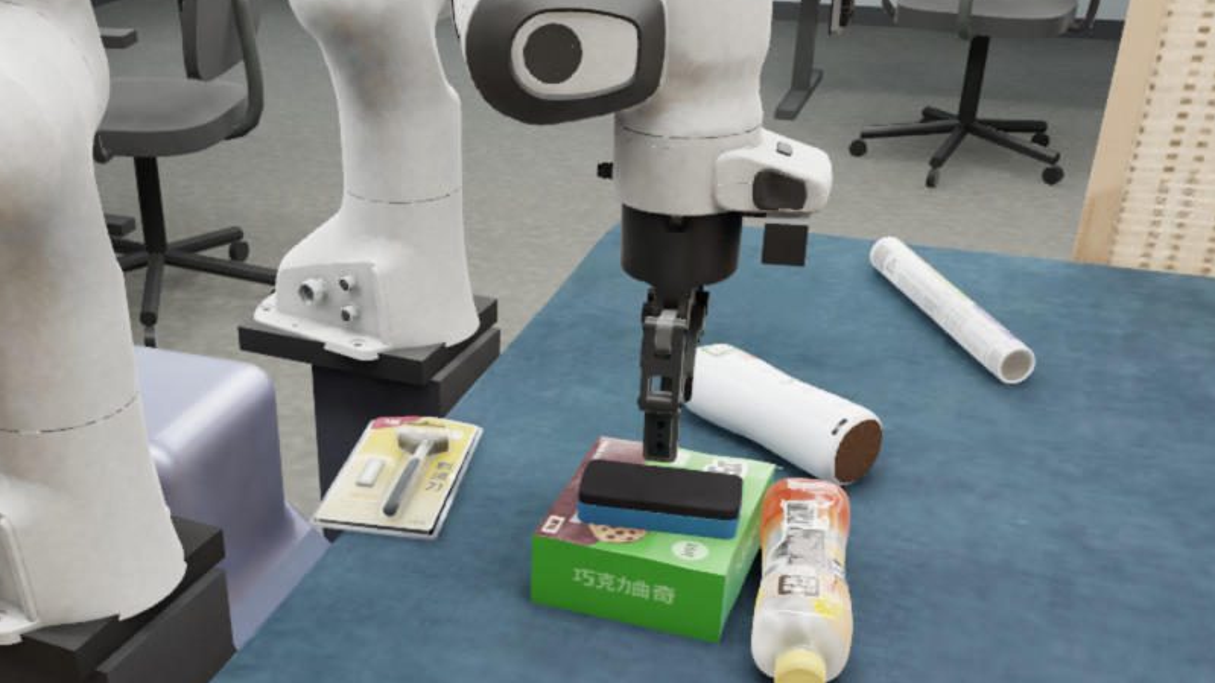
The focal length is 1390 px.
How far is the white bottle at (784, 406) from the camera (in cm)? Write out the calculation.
True size ≈ 6.0 cm
Endpoints: (766, 446), (797, 380)
Apparent size = √((797 − 766)² + (446 − 380)²) = 73 px
Distance from the camera = focal length × true size ÷ apparent size = 1390 × 6.0 ÷ 73 = 114.2 cm
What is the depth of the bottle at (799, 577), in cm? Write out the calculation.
True size ≈ 5.4 cm
Endpoints: (762, 575), (846, 581)
Apparent size = √((846 − 762)² + (581 − 575)²) = 84 px
Distance from the camera = focal length × true size ÷ apparent size = 1390 × 5.4 ÷ 84 = 89.4 cm
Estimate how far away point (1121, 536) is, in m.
1.048
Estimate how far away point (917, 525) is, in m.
1.065
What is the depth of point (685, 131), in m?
0.799
